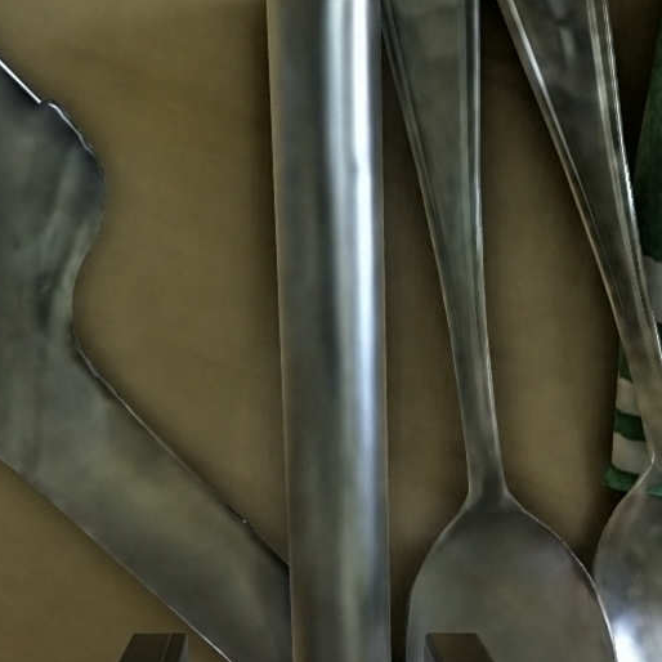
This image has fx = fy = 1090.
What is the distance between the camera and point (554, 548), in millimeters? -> 215mm
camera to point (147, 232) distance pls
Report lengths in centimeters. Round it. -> 21cm
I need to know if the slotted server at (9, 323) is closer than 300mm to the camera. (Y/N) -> Y
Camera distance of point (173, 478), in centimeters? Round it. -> 21cm
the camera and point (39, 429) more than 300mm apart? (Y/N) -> N
